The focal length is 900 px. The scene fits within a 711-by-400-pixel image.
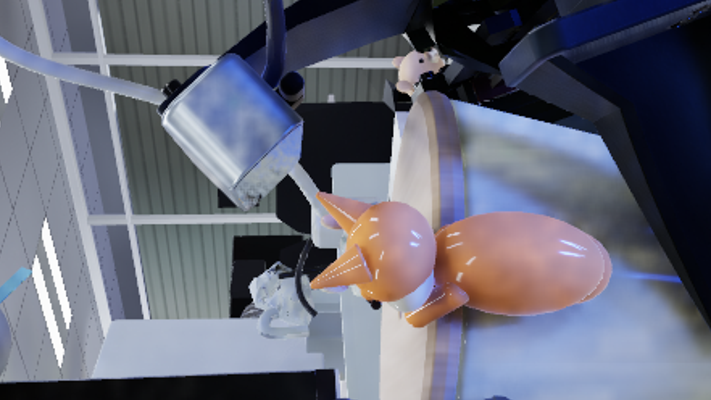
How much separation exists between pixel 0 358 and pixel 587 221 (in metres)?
0.410

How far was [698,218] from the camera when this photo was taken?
18.2 centimetres

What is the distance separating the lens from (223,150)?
18.7 centimetres

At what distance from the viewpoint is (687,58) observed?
0.179 metres

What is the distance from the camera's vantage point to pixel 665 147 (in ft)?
0.591

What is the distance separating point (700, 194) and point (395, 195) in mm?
94

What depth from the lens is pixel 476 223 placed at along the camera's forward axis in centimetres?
16.6

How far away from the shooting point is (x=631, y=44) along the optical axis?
7.00 inches

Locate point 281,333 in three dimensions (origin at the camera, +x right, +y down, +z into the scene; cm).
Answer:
(-7.1, 12.8, 88.1)

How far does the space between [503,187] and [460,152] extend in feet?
0.038

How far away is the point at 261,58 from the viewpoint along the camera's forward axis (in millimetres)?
213

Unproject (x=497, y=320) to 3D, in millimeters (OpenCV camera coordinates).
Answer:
(28, 24, 177)

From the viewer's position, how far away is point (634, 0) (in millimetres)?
153

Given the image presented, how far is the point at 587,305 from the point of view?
7.13 inches

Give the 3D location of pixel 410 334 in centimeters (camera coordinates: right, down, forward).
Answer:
(1.2, 3.0, 20.2)
